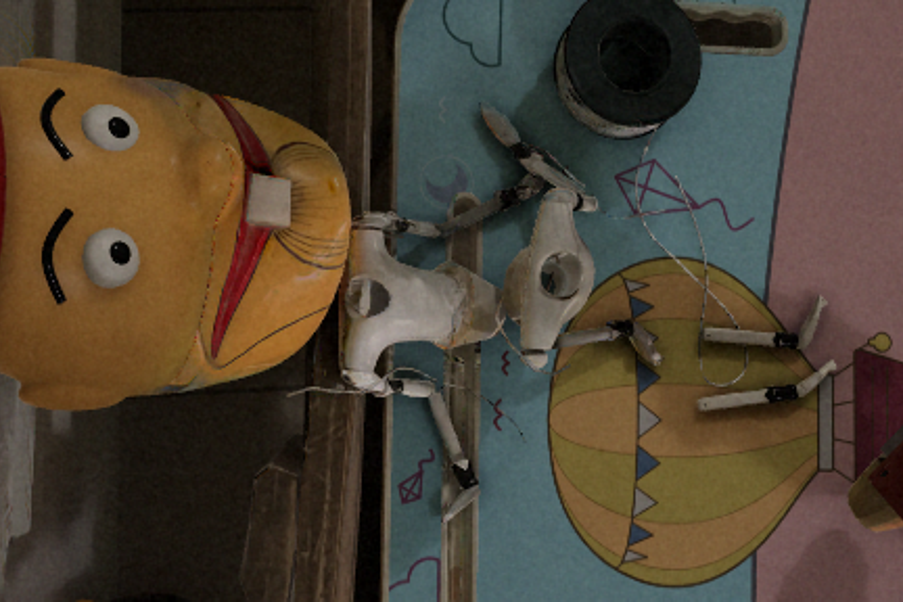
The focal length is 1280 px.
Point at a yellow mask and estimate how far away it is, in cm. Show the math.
Position in the image: (170, 268)
Edge pixels: (157, 77), (157, 395)
Size in the image = 395 − 77 = 318 px
True size ≈ 15.7 cm
Distance from the camera = focal length × true size ÷ size in the image = 1280 × 15.7 ÷ 318 = 63.2 cm
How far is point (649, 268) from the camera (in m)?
0.81
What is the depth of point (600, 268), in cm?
80.3
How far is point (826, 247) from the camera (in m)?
0.83
